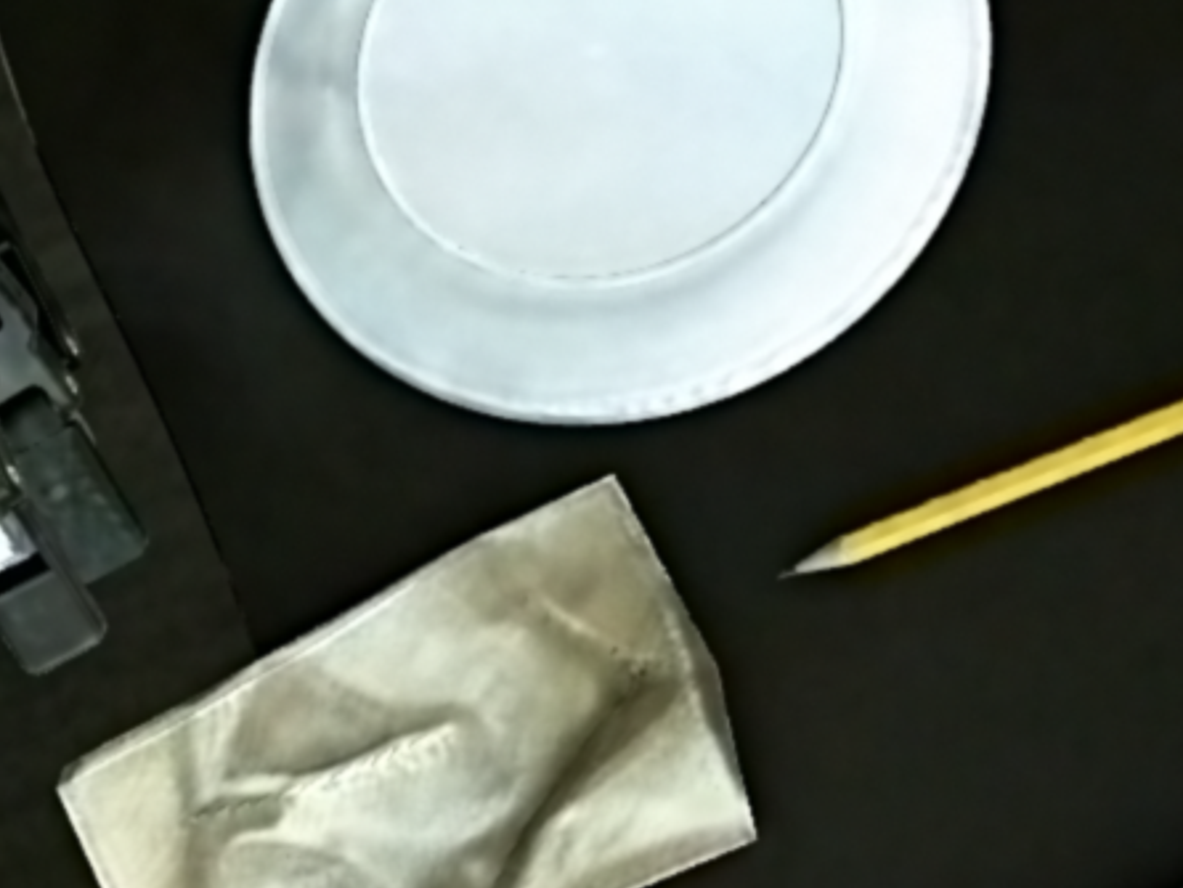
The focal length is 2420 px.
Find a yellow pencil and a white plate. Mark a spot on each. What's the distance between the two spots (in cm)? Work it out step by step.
Yellow pencil: pixel (982, 502), depth: about 56.5 cm
White plate: pixel (754, 110), depth: about 60.1 cm
Offset across the image: about 10.9 cm
Depth offset = 60.1 - 56.5 = 3.6 cm
Straight-line distance = sqrt(offset across the image^2 + depth offset^2) = sqrt(10.9^2 + 3.6^2) = 11.5 cm
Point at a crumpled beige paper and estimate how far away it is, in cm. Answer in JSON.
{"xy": [449, 828], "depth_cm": 58.4}
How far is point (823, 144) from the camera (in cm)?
59.4
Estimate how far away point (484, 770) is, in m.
0.586
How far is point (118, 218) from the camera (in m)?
0.661
